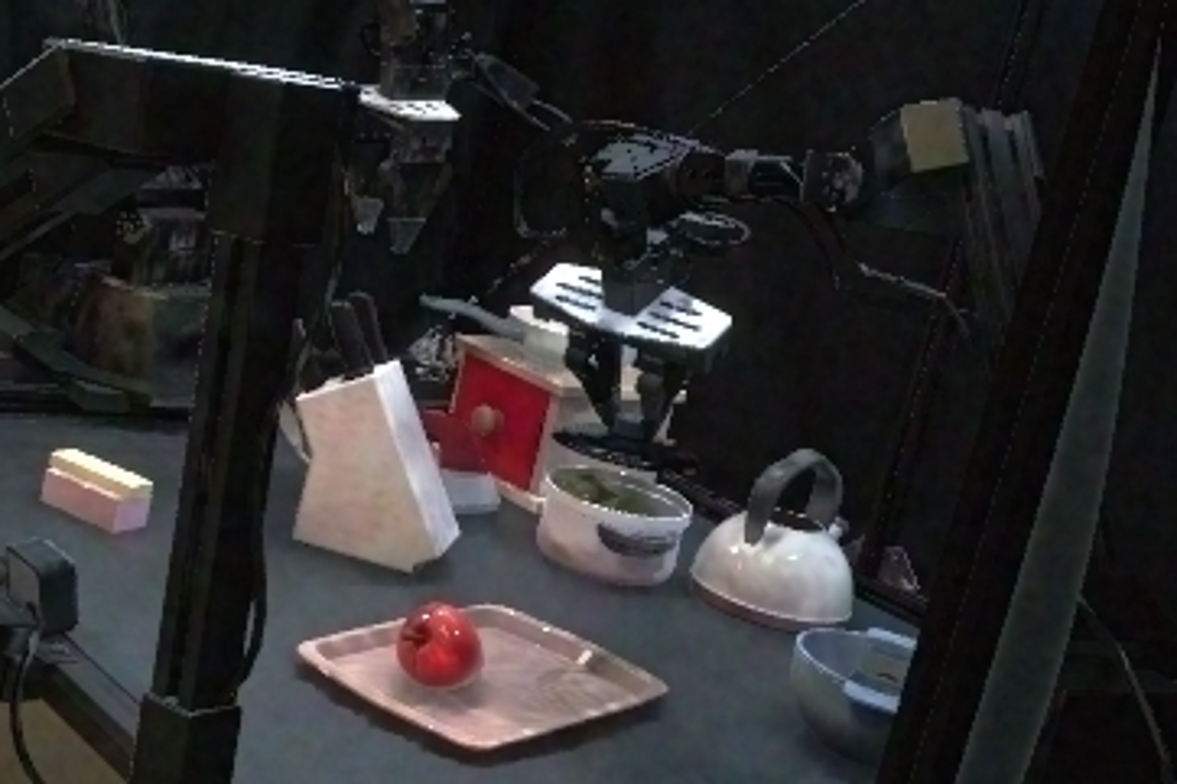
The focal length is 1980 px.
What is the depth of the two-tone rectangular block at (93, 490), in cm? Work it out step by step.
True size: about 7.9 cm
Opposite edges: (45, 471), (148, 513)
Size in pixels = sqrt((148 - 45)^2 + (513 - 471)^2) = 111 px
Distance from the camera = focal length * true size / size in pixels = 1980 * 7.9 / 111 = 140.9 cm
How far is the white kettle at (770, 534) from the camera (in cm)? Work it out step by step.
True size: about 11.9 cm
Opposite edges: (770, 465), (770, 627)
Size in pixels = 627 - 465 = 162 px
Distance from the camera = focal length * true size / size in pixels = 1980 * 11.9 / 162 = 145.4 cm
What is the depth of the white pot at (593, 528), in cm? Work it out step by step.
True size: about 10.9 cm
Opposite edges: (543, 509), (679, 543)
Size in pixels = sqrt((679 - 543)^2 + (543 - 509)^2) = 140 px
Distance from the camera = focal length * true size / size in pixels = 1980 * 10.9 / 140 = 154.2 cm
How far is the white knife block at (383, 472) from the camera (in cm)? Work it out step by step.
True size: about 10.5 cm
Opposite edges: (299, 503), (432, 455)
Size in pixels = sqrt((432 - 299)^2 + (503 - 455)^2) = 141 px
Distance from the camera = focal length * true size / size in pixels = 1980 * 10.5 / 141 = 147.4 cm
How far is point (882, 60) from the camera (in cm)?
163.5
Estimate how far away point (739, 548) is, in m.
1.477
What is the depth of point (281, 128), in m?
0.581
